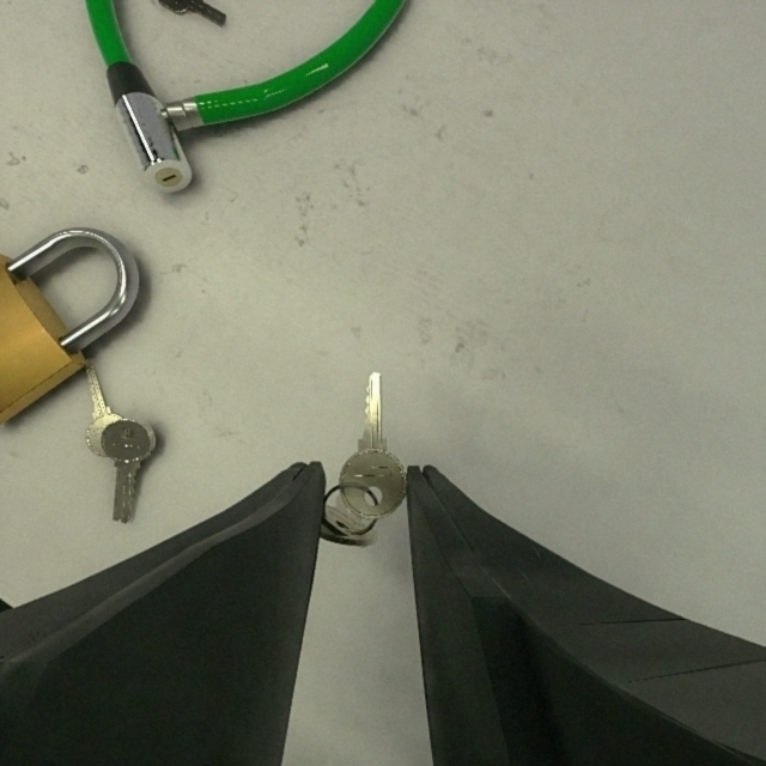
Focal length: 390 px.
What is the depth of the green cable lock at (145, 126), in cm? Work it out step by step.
True size ≈ 2.1 cm
Edges: (125, 135), (165, 118)
Size in the image = √((165 − 125)² + (135 − 118)²) = 43 px
Distance = focal length × true size ÷ size in the image = 390 × 2.1 ÷ 43 = 19.0 cm
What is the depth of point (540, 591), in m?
0.04
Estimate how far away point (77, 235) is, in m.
0.19
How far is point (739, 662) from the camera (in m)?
0.03
